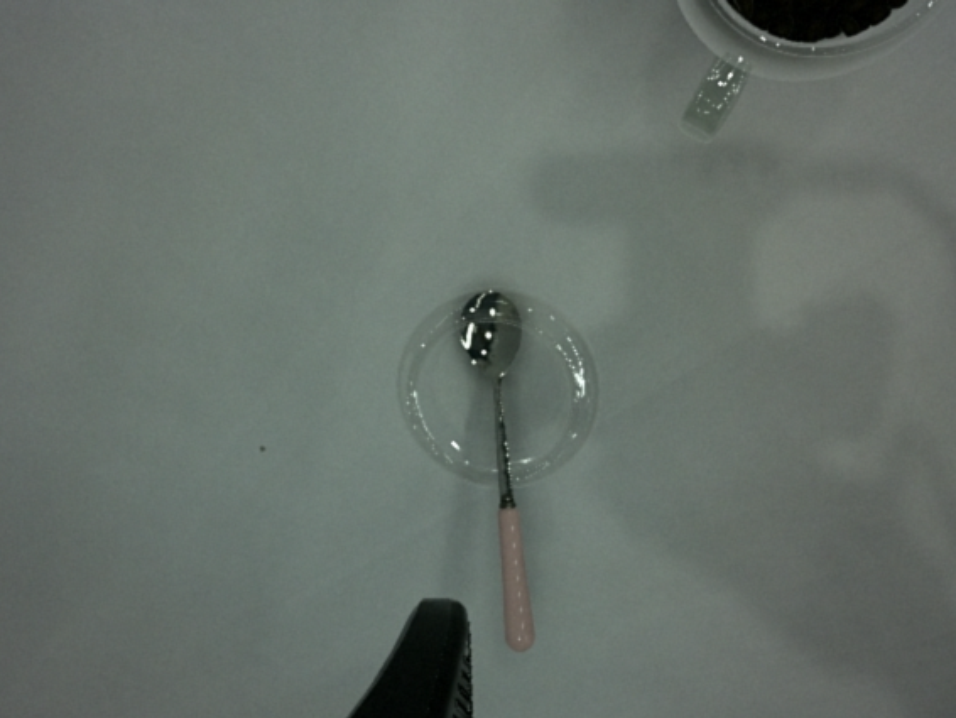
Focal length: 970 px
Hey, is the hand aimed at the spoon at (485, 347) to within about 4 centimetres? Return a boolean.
False
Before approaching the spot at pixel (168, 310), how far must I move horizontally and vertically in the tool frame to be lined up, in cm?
20.2 centimetres to the left, then 5.8 centimetres down.
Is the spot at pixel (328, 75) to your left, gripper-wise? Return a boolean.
True
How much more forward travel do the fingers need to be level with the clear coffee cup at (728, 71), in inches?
Around 9.7 inches.
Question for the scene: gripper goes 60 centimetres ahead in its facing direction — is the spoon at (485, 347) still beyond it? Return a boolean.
False
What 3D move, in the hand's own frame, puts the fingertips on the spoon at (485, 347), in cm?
5.3 centimetres to the left, then 6.5 centimetres down, then 29.9 centimetres forward.
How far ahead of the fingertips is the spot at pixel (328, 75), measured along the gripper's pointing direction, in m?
Around 0.329 metres.
